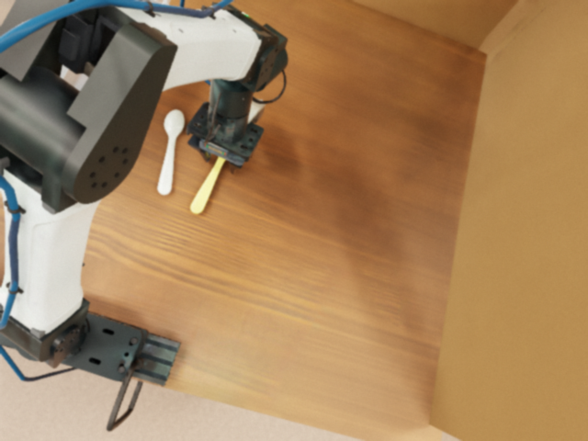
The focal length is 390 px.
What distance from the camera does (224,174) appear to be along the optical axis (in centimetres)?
67.0

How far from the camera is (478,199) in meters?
0.678

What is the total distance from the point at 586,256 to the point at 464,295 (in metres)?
0.225

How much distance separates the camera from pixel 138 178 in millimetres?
644

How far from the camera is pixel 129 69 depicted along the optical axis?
23.6 centimetres

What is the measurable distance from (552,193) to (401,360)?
0.335 meters

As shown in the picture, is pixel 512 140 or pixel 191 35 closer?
pixel 191 35

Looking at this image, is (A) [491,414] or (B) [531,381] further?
(A) [491,414]

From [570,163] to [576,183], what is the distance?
3.5 cm

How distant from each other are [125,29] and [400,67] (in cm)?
66.8

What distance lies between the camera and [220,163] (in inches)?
25.97

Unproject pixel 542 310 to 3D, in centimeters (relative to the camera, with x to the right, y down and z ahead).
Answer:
(29.5, 10.6, 46.1)

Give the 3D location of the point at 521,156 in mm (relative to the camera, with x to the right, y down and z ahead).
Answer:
(349, -98, 596)

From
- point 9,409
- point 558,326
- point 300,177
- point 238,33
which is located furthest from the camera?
point 9,409

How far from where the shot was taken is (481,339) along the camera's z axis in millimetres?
553

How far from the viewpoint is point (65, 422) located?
1165mm

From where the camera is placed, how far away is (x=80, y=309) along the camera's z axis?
0.427 m

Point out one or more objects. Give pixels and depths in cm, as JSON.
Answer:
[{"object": "yellow spoon", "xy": [208, 188], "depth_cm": 64.7}]
